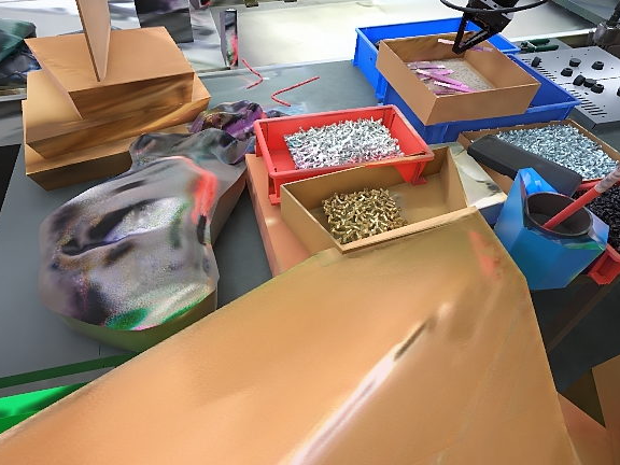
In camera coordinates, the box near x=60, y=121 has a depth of 65.5 centimeters.
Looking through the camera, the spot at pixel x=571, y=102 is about 78.2 centimeters away.
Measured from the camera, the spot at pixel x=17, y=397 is 43.4 centimeters away.
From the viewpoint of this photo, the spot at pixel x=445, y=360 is 39.1 centimeters away.
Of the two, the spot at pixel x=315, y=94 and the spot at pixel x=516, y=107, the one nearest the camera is the spot at pixel x=516, y=107.
